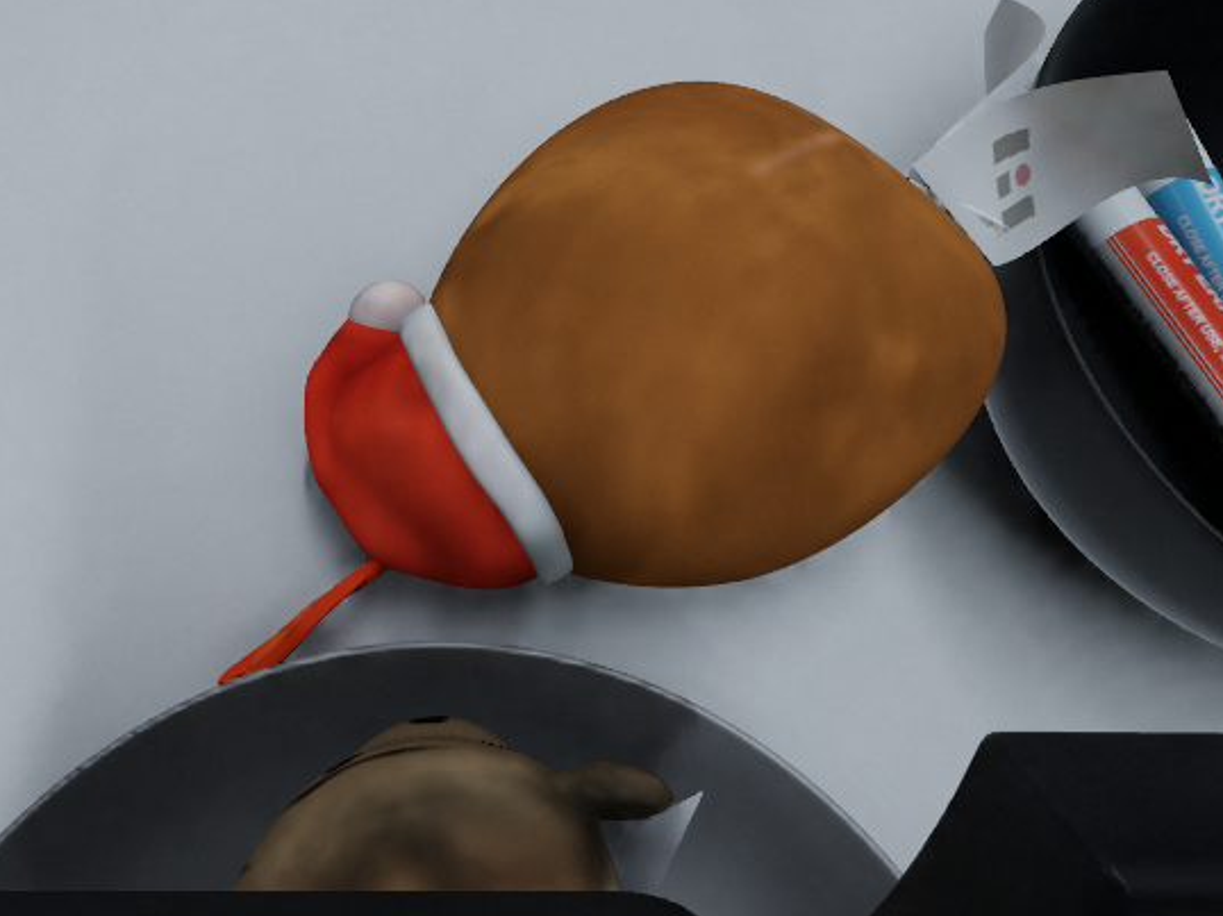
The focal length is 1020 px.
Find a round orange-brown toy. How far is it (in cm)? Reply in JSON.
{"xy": [594, 426], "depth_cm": 16.5}
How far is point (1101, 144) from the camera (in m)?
0.17
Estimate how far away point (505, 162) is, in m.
0.27
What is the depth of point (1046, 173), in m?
0.17
